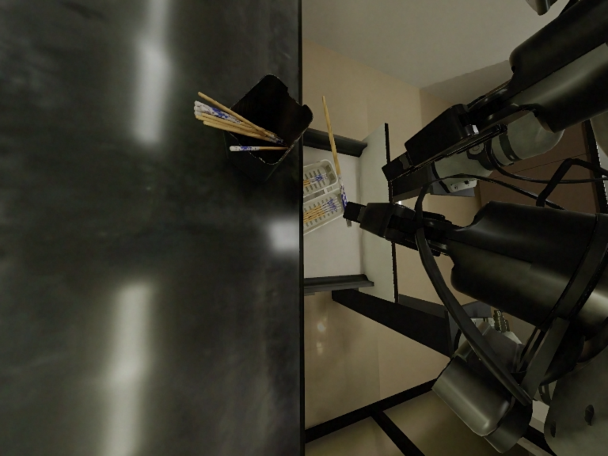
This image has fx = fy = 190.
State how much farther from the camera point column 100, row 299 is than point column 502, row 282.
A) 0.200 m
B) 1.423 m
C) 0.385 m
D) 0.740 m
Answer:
A
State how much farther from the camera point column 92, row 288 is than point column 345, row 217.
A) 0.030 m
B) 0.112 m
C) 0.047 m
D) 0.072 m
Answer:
D
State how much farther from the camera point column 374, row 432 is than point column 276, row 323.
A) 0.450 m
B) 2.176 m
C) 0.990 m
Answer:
C
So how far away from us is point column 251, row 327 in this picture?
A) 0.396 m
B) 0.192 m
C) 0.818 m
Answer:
A
